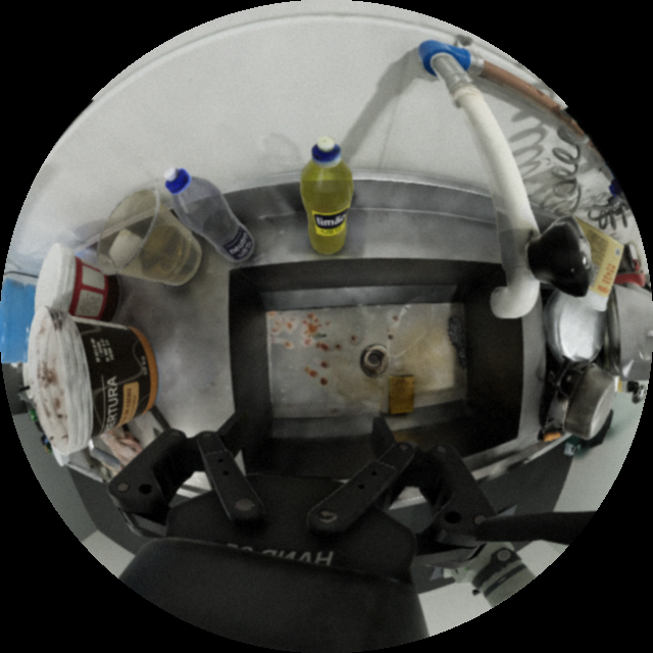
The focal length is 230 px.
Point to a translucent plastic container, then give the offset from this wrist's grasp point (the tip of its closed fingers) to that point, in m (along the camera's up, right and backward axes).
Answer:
(141, 212), offset (0.261, -0.303, -0.104)

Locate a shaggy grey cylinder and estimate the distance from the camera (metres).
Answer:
(458,335), 0.578 metres

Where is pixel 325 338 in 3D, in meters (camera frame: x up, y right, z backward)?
(-0.031, -0.001, -0.594)

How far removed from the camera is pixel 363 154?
246 millimetres

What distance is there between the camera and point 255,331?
0.519 meters

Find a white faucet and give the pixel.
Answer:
(515, 204)

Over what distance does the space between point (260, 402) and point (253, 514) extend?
1.642 ft

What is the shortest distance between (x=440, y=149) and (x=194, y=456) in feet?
1.330

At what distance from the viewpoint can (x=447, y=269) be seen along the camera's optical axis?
0.451 m

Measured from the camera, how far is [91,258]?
1.096 ft

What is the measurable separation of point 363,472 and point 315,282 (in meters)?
0.482

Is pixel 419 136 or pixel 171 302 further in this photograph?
pixel 171 302

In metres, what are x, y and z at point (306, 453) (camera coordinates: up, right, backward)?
(-0.288, -0.045, -0.454)

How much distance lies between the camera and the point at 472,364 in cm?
55.7

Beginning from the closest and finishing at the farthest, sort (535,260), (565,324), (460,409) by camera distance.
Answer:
(535,260) < (565,324) < (460,409)

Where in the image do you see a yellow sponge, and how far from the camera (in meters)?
(398,401), 0.568 meters

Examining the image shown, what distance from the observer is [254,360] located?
1.635ft

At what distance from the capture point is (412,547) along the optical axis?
0.040 m

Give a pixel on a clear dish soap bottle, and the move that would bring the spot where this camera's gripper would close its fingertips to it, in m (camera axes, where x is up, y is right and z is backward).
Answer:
(192, 192), offset (0.210, -0.131, -0.027)

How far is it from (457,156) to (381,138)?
121mm

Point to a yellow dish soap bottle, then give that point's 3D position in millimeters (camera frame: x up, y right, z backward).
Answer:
[317,186], at (138, -9, -193)

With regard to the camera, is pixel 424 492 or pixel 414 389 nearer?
pixel 424 492

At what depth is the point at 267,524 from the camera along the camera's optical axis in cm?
5.0
